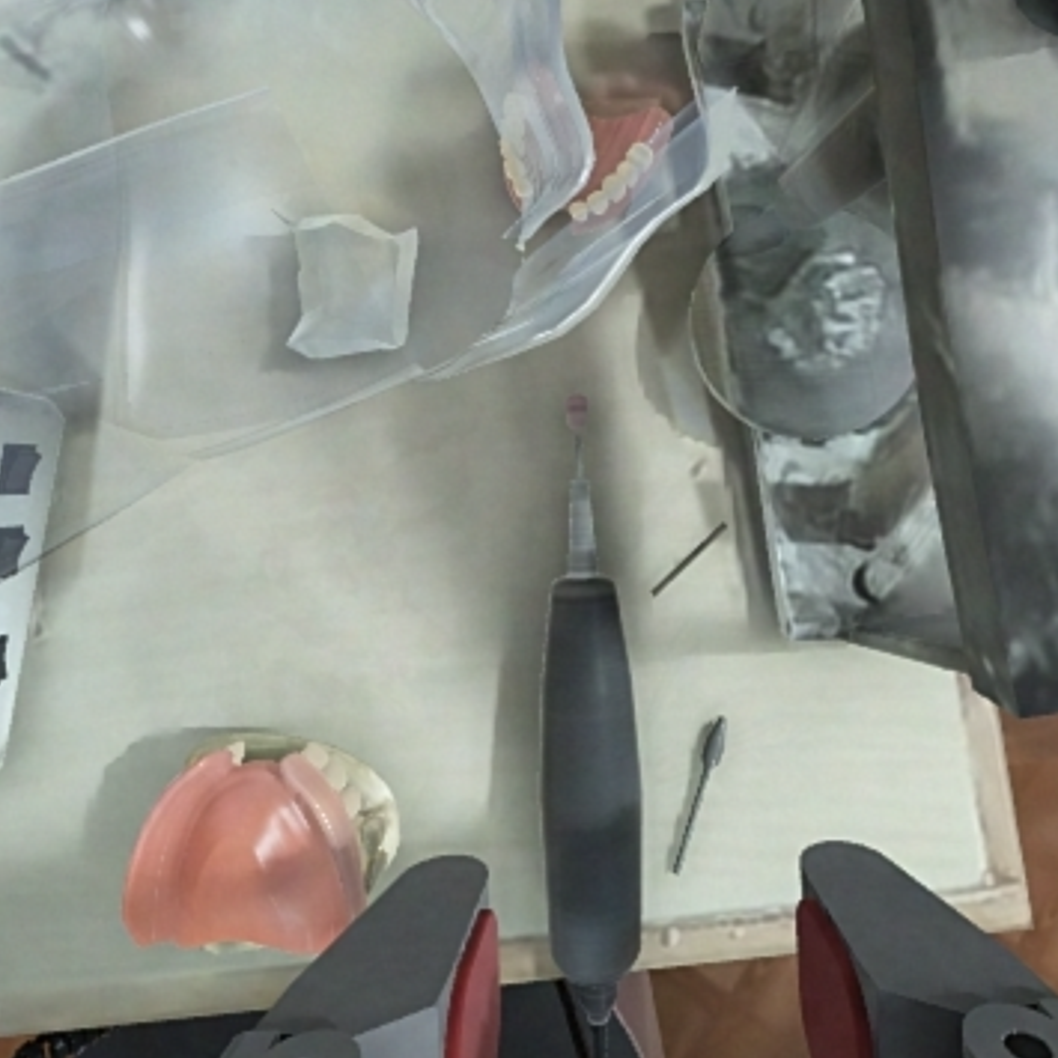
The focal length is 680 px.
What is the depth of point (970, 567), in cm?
10.3
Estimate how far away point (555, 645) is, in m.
0.19
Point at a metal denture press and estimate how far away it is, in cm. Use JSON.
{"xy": [958, 424], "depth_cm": 9.9}
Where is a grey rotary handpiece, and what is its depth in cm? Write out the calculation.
Position in the image: (594, 743)
Opposite edges: (591, 515), (591, 1021)
Size in the image = 1021 - 515 = 506 px
Real size ≈ 14.1 cm
Distance = focal length · real size / size in the image = 680 · 14.1 / 506 = 18.9 cm
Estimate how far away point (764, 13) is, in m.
0.20
